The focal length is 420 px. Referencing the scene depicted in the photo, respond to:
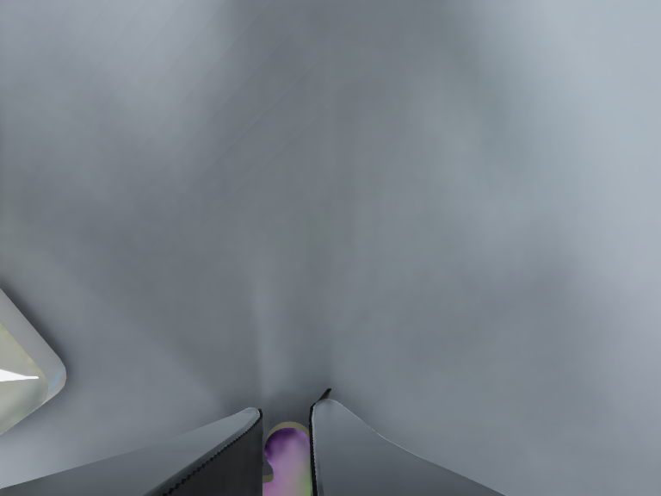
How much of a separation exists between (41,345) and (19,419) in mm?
13

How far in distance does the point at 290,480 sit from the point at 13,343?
5.6 centimetres

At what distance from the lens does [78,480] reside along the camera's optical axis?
0.111 feet

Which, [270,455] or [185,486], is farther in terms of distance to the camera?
[270,455]

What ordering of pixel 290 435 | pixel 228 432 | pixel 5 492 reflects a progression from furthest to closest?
1. pixel 290 435
2. pixel 228 432
3. pixel 5 492

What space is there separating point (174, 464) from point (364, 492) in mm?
19

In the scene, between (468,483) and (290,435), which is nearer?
(468,483)

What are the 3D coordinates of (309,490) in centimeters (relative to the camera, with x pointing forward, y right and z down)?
(7.9, -0.4, 4.5)

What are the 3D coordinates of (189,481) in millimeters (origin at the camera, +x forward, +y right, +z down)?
(37, -12, 21)

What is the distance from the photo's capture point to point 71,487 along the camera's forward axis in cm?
3.2

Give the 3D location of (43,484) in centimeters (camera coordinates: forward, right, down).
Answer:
(3.2, -2.2, 1.8)

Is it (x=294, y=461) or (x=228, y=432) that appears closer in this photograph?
(x=228, y=432)

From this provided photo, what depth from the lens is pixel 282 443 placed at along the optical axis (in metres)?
0.077

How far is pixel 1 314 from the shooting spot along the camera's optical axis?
75 mm

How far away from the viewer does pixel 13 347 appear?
7.5 cm

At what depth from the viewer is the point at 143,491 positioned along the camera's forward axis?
0.103 ft

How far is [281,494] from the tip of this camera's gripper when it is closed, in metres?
0.011

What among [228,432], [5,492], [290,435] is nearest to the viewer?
[5,492]

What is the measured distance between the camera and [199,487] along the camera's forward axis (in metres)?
0.039

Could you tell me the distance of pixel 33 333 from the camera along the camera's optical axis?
0.259 ft

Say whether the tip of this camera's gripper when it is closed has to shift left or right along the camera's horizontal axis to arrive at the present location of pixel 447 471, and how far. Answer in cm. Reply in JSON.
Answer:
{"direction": "right", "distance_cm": 1.7}

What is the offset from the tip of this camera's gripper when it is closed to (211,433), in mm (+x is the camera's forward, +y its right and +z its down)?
(-25, -8, -11)

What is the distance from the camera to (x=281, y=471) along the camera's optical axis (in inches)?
3.07
